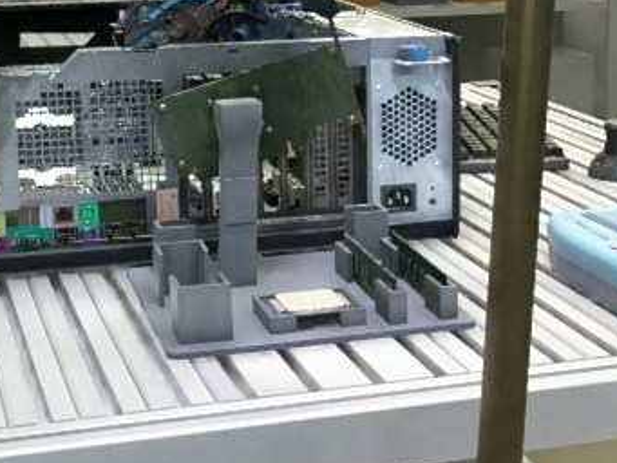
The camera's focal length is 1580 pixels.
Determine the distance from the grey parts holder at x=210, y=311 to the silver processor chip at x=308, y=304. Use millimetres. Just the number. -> 72
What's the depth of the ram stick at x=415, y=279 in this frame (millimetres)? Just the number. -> 1133
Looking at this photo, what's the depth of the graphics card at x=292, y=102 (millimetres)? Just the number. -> 1188
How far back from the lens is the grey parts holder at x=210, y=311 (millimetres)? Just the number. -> 1028
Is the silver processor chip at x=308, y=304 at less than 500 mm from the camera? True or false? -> False
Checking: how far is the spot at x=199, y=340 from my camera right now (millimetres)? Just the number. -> 1030
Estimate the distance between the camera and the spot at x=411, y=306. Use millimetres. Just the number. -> 1101
